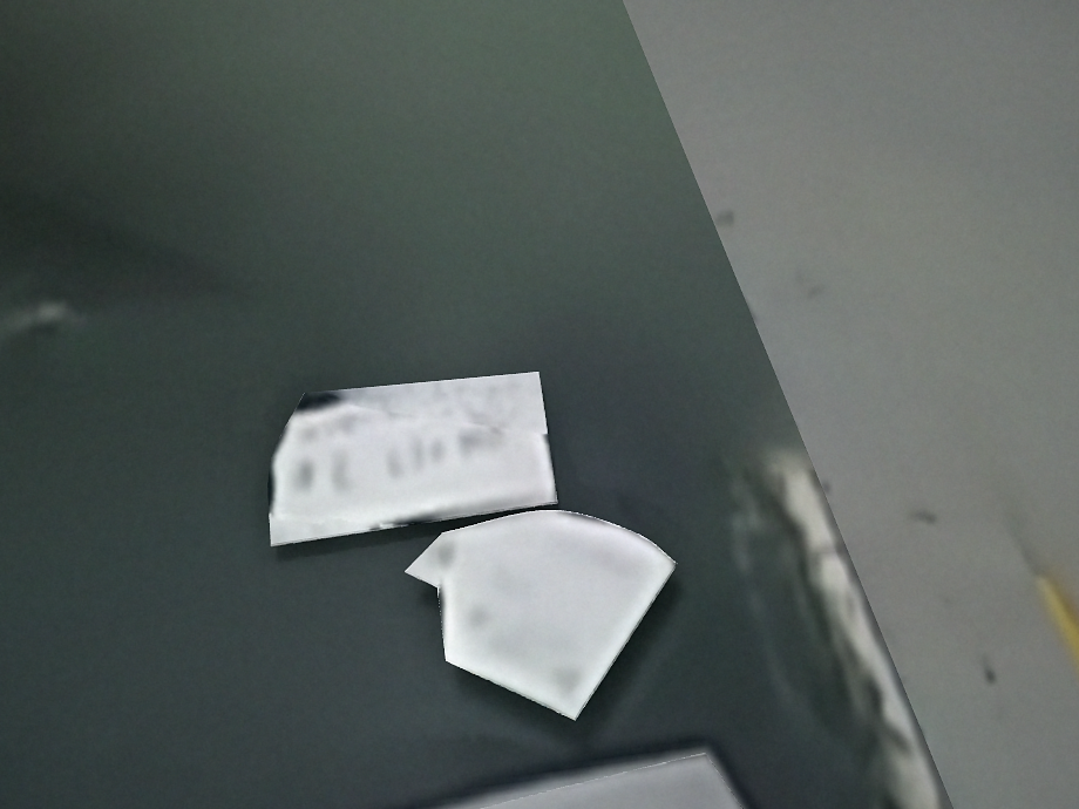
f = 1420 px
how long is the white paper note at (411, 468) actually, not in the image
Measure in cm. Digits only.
6.3
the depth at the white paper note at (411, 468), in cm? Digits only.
31.6
